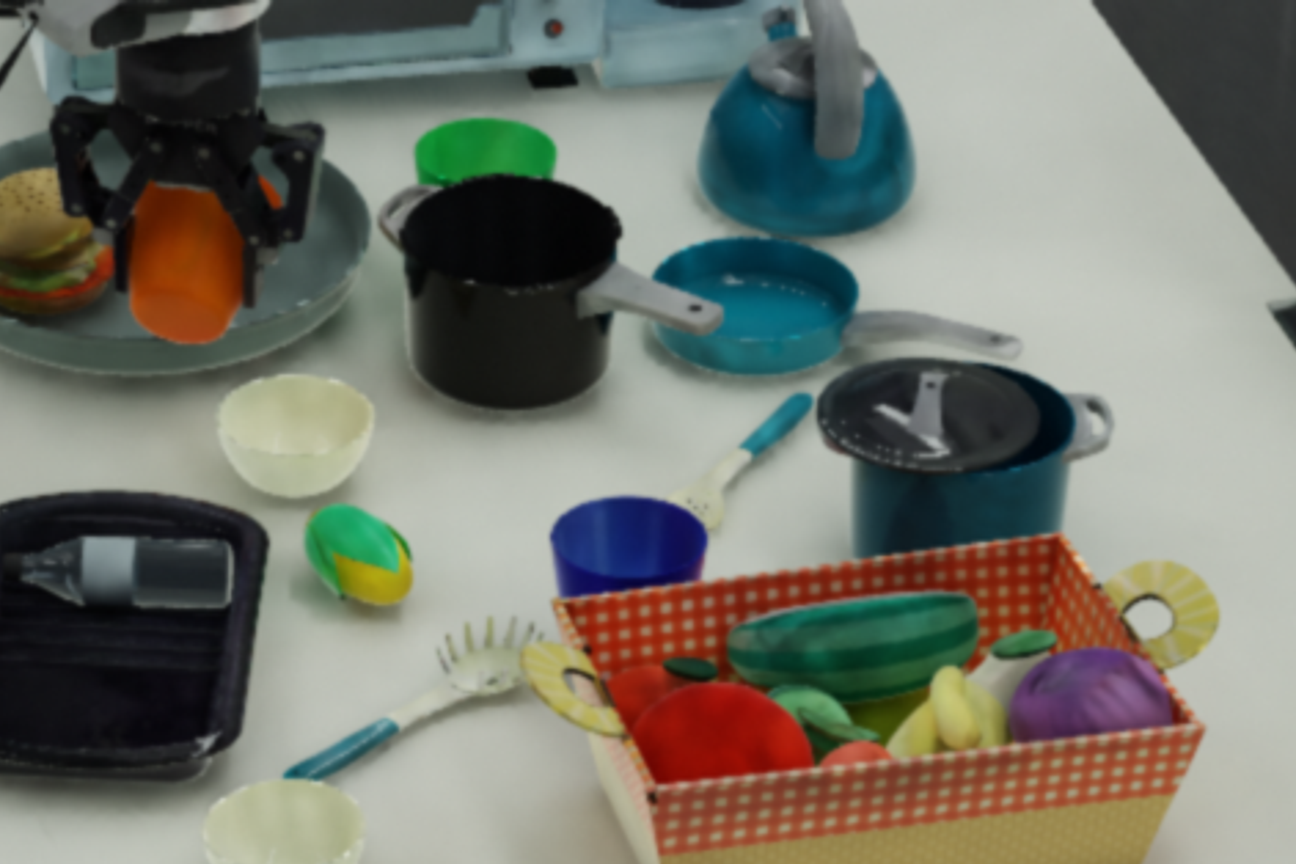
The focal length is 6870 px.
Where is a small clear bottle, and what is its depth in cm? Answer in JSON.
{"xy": [89, 581], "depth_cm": 347.0}
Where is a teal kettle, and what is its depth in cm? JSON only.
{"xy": [747, 130], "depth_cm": 380.1}
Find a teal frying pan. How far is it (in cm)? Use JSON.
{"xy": [774, 334], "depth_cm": 371.6}
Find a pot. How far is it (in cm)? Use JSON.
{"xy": [515, 243], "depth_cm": 370.9}
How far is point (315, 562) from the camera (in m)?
3.49
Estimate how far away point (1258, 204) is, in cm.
489.2
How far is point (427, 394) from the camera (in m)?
3.67
